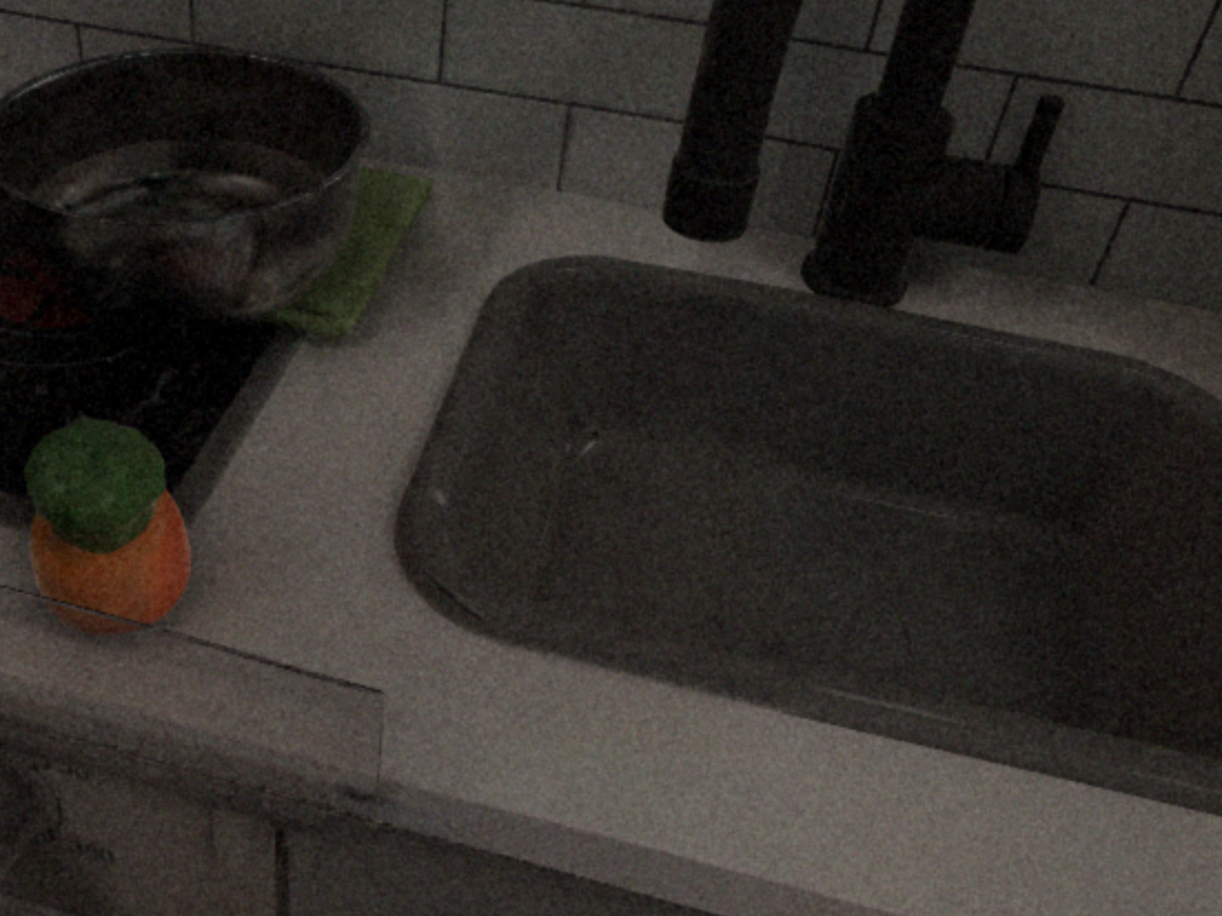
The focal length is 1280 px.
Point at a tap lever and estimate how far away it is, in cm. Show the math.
Position in the image: (1019, 205)
Opposite edges: (1003, 252), (1046, 95)
Size in the image = √((1046 − 1003)² + (252 − 95)²) = 163 px
Actual size ≈ 5.1 cm
Distance from the camera = focal length × actual size ÷ size in the image = 1280 × 5.1 ÷ 163 = 40.0 cm
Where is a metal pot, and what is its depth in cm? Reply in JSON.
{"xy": [233, 174], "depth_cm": 45.7}
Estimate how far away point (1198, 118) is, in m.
0.42
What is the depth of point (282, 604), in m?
0.32
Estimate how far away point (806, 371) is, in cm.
44.4
